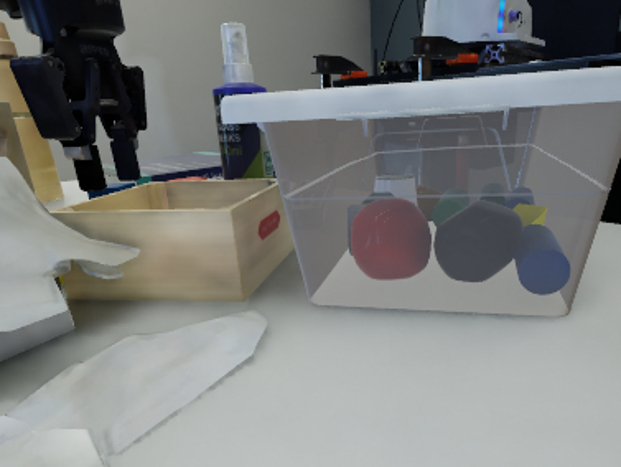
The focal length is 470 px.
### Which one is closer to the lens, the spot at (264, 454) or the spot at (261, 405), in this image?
The spot at (264, 454)

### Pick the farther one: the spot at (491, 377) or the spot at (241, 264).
The spot at (241, 264)

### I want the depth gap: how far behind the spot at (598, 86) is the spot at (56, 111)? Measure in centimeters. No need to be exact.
20 cm

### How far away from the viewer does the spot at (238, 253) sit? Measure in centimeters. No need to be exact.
30 cm

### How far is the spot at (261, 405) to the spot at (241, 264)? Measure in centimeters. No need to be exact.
13 cm

